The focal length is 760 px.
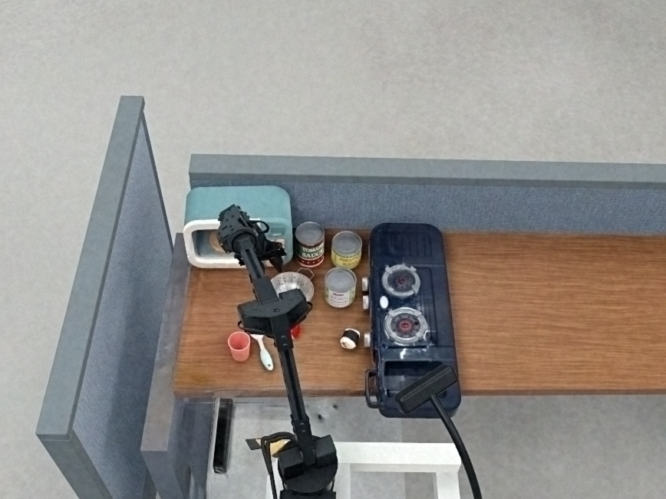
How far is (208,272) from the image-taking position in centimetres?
162.3

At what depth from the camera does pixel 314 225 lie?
5.299 feet

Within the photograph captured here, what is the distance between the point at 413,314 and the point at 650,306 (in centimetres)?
51.6

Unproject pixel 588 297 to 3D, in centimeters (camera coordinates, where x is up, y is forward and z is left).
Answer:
(-10.1, 161.6, -54.1)

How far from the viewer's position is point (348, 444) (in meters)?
1.39

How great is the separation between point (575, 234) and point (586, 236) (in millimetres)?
26

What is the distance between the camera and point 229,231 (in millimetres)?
1304

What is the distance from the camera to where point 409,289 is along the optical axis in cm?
155.6

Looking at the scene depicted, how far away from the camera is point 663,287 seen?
163.6 cm

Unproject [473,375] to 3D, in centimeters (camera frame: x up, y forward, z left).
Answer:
(-24.6, 149.3, -27.4)

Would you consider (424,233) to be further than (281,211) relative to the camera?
Yes

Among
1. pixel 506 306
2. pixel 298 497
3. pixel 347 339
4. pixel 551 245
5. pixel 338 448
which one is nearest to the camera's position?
pixel 298 497

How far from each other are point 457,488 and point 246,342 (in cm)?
48.3

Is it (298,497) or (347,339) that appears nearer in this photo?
(298,497)

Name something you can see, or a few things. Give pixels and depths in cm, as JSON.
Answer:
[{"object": "pink cup", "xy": [236, 339], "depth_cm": 149.2}, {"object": "tomato sauce can", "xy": [301, 251], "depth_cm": 160.1}]

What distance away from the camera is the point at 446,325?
1506mm

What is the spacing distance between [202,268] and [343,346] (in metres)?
0.35

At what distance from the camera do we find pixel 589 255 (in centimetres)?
168.3
